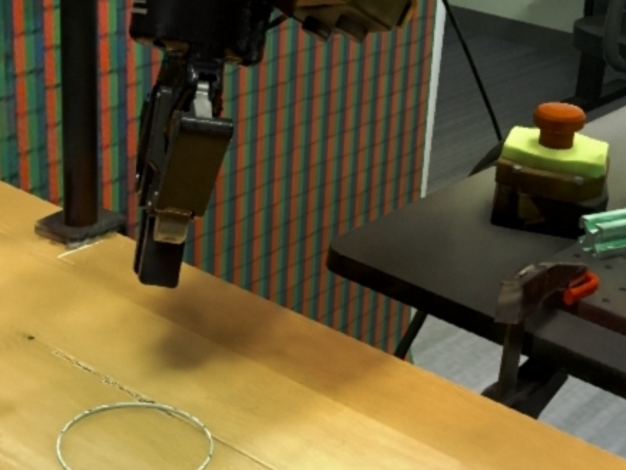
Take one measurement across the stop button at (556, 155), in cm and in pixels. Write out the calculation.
Actual span ≈ 10.6 cm
Endpoints: (543, 234), (566, 103)
Span in the image = √((566 - 543)² + (234 - 103)²) = 133 px
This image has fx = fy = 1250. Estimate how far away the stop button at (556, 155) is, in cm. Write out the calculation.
Depth = focal length × actual span / span in the image = 1250 × 10.6 / 133 = 99.6 cm
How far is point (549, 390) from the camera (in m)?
0.860
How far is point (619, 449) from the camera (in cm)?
223.6
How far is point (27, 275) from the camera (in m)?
0.824
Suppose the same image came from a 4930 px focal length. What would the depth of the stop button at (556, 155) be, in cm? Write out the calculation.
Depth = focal length × actual span / span in the image = 4930 × 10.6 / 133 = 392.9 cm
